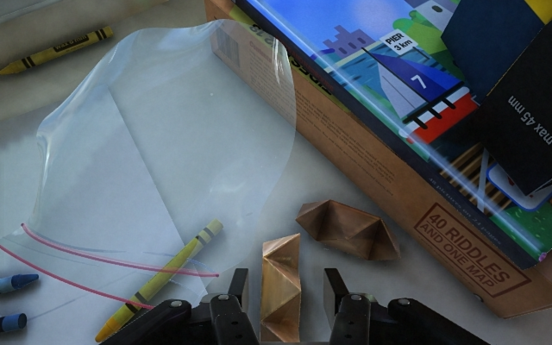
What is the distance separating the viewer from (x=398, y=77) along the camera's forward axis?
0.689ft

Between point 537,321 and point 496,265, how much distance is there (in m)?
0.06

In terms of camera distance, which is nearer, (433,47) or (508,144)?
(508,144)

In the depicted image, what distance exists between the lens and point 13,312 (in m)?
0.20

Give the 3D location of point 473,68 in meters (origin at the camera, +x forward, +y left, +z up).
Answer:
(0.204, -0.113, 0.060)

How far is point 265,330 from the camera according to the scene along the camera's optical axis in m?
0.18

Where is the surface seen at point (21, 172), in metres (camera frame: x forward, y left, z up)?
(0.240, 0.171, 0.000)

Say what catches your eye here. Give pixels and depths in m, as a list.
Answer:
- yellow crayon (20, 64): 0.281 m
- clear plastic bag (128, 186): 0.172 m
- blue cylinder (20, 322): 0.189 m
- blue crayon (21, 279): 0.199 m
- brown faceted block (275, 255): 0.201 m

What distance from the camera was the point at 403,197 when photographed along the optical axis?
20.9cm

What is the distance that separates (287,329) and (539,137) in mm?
150

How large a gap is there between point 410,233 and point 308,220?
0.07m

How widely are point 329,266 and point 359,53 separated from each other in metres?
0.13

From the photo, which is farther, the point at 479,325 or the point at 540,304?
the point at 479,325

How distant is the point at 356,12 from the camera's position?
0.782ft

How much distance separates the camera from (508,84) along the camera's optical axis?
0.16 metres

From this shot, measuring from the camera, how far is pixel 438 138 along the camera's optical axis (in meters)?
0.19

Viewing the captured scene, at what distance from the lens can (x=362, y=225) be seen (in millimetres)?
208
